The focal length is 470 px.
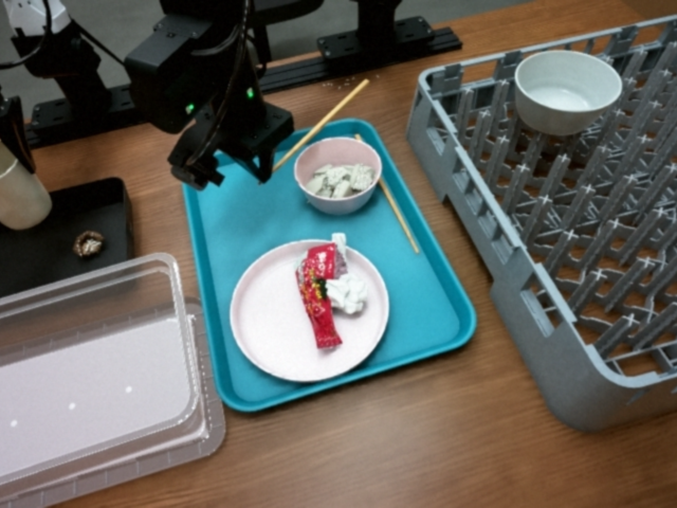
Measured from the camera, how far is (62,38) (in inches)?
24.91

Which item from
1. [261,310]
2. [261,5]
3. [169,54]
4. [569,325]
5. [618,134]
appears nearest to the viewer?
[169,54]

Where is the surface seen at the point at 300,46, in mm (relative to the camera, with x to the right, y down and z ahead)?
(-179, -985, 2216)

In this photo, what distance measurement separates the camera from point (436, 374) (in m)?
0.52

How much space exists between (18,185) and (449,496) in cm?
56.3

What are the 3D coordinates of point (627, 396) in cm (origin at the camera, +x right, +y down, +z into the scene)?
(25.0, 12.3, 41.6)

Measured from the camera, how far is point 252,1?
0.42 m

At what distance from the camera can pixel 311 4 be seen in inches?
60.97

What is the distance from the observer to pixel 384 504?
1.473 ft

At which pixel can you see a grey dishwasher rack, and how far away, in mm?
(605, 150), 571 mm

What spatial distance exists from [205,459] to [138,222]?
35.2cm

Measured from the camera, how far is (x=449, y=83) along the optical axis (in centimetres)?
69.0

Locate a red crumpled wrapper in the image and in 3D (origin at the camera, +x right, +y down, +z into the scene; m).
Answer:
[315, 272], at (-0.027, 0.022, 0.547)

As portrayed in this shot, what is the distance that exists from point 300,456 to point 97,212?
46.0 centimetres

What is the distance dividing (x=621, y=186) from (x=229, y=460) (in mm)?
531

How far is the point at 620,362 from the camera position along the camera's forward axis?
1.704ft

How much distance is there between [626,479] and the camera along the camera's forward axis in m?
0.45

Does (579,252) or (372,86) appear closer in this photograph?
(579,252)

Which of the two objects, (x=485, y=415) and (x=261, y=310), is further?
(x=261, y=310)

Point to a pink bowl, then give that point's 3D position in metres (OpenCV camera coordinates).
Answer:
[346,153], at (0.011, -0.145, 0.682)
